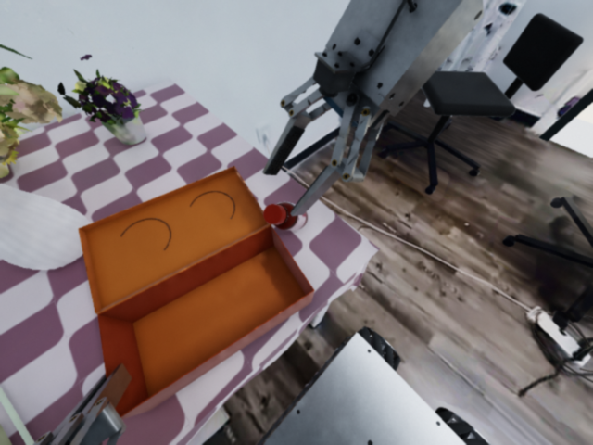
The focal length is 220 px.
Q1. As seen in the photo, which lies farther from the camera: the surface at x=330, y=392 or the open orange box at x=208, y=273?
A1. surface at x=330, y=392

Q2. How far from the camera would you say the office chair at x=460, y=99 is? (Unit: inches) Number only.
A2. 46.3

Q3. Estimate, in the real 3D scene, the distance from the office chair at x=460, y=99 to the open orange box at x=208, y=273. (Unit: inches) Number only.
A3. 59.5

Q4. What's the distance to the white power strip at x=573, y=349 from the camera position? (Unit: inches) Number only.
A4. 36.8

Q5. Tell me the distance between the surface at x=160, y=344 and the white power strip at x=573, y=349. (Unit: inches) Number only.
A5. 61.2

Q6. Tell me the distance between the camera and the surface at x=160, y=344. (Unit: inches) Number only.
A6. 12.2

